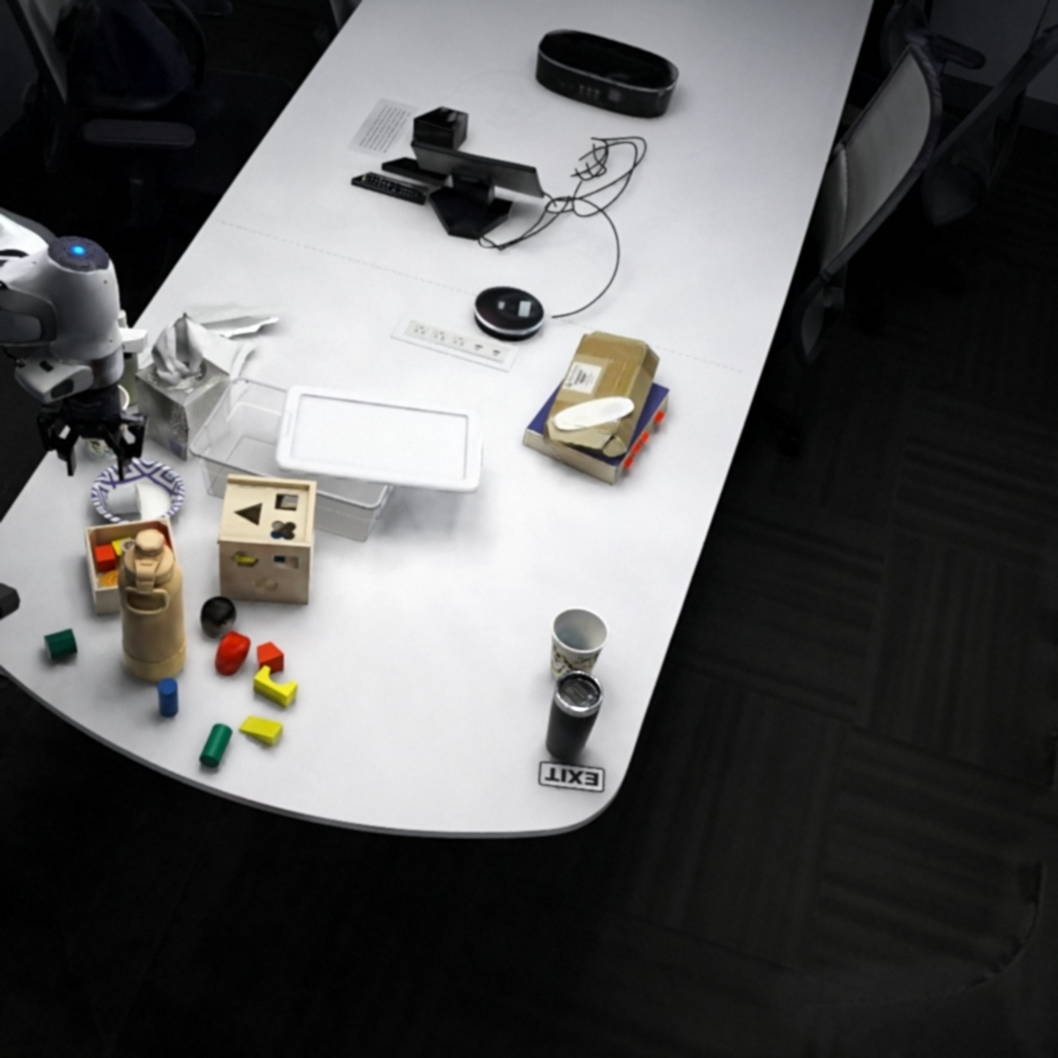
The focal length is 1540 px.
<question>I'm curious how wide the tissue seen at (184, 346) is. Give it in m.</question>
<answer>about 0.08 m</answer>
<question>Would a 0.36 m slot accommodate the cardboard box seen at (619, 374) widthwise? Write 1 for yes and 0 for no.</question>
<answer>1</answer>
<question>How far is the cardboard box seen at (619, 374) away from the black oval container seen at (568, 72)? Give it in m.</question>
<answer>about 1.03 m</answer>
